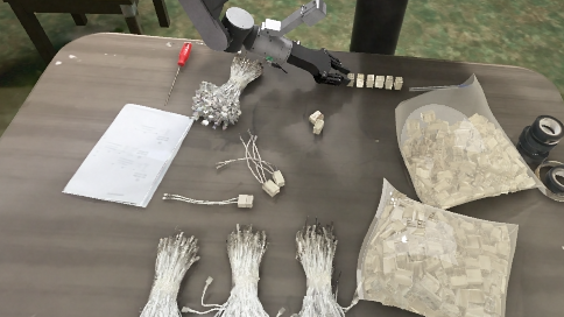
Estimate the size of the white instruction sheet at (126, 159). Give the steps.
Real size: about 20.7 cm
Opposite edges: (104, 199), (156, 108)
Apparent size = sqrt((156 - 104)^2 + (199 - 108)^2) = 105 px
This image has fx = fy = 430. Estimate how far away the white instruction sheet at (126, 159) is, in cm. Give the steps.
Distance = focal length * real size / apparent size = 430 * 20.7 / 105 = 84.8 cm
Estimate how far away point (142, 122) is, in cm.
85.2
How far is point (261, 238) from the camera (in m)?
0.726
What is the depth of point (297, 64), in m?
0.903
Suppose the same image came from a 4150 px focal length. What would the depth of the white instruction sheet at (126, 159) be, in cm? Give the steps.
Distance = focal length * real size / apparent size = 4150 * 20.7 / 105 = 818.1 cm
